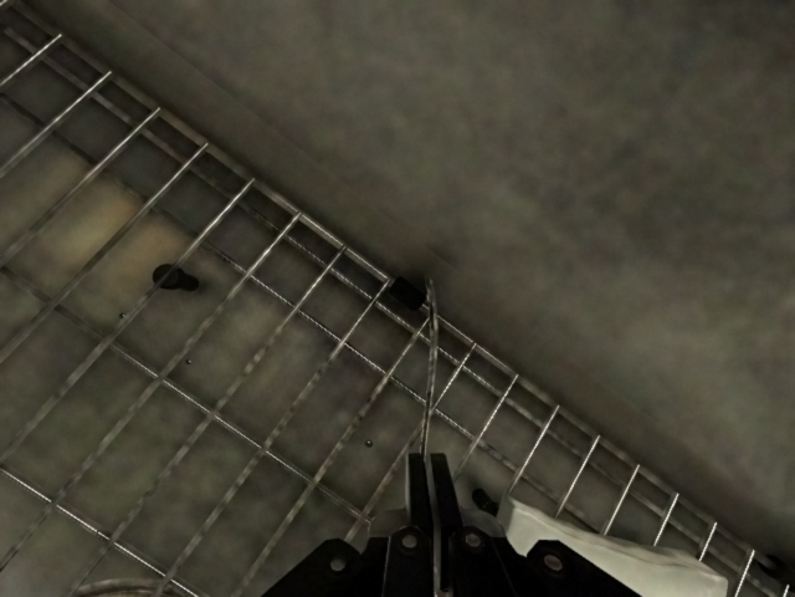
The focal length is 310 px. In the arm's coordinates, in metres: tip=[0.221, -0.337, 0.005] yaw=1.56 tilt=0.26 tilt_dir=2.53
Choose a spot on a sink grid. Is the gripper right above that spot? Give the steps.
Sink grid: pixel (416, 301)
Spot straight below the gripper: (407, 439)
Offset right in the picture ≈ 0.000 m
Offset up in the picture ≈ 0.073 m
Picture right, in the arm's axes = (cos(yaw), sin(yaw)) = (cos(1.56), sin(1.56)) = (0.011, 1.000)
Picture up, in the arm's axes = (-sin(yaw), cos(yaw)) = (-1.000, 0.011)
Move = offset right × picture right + offset up × picture up = 0.000 × (0.011, 1.000) + 0.073 × (-1.000, 0.011) = (-0.073, 0.001) m
New position = tip + move = (0.221, -0.337) + (-0.073, 0.001) = (0.148, -0.336) m
Length of the move = √((-0.073)² + 0.001²) = 0.073 m
Lined up (within 0.02 m)? 0.073 ≥ 0.02, so no
